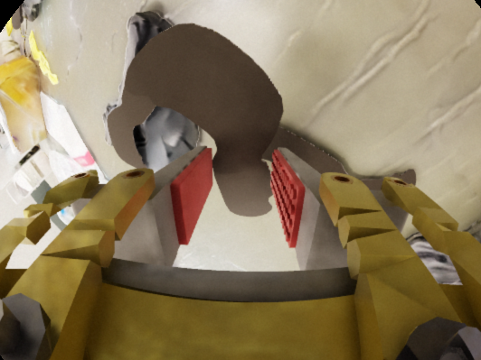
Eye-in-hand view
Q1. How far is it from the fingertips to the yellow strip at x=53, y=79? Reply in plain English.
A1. Around 366 mm to the yellow strip at x=53, y=79.

